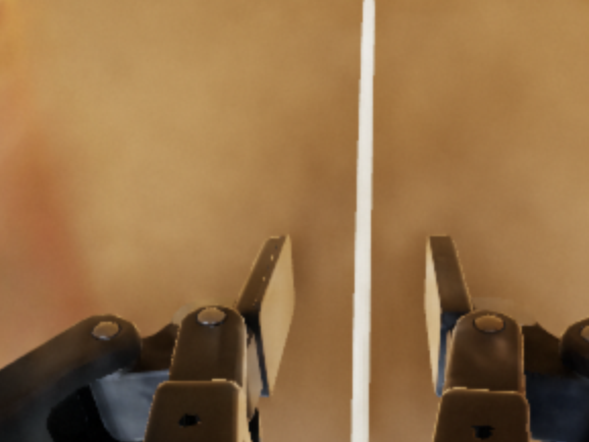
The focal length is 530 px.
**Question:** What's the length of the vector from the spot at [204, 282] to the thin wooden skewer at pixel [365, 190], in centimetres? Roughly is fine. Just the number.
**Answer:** 5

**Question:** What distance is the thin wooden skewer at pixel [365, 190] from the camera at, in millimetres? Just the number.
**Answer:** 143

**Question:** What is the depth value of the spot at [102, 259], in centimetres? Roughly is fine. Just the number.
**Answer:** 15

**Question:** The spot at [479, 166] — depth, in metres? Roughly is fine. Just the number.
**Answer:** 0.14

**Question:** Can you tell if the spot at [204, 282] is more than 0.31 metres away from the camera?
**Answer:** no

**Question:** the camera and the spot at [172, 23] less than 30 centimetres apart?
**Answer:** yes

